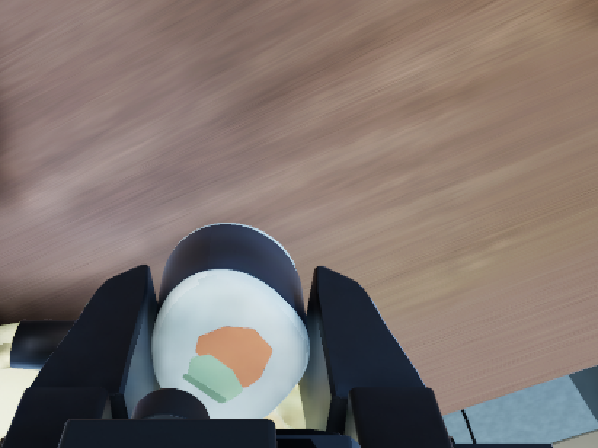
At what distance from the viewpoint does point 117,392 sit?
0.10 m

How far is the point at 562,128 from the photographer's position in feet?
0.64

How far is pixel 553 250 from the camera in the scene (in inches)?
8.49

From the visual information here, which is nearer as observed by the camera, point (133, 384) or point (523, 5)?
point (133, 384)

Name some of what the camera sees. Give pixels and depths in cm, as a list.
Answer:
- sushi roll [216, 271]: 11.3 cm

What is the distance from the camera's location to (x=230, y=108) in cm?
18.6

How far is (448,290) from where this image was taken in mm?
221

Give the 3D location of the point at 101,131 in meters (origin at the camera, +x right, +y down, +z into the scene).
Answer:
(-0.058, -0.027, 0.187)

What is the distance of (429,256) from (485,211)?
0.02 metres

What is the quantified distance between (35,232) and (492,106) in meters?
0.14

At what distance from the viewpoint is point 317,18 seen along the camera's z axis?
176 millimetres

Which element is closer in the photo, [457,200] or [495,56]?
[495,56]

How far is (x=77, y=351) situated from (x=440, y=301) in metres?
0.14

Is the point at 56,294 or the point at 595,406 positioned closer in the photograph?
the point at 56,294

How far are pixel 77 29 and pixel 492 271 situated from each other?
0.485 ft

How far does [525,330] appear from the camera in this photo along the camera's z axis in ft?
0.76

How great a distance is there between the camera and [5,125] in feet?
0.60

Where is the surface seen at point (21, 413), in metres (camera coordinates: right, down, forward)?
(-0.039, 0.027, 0.089)
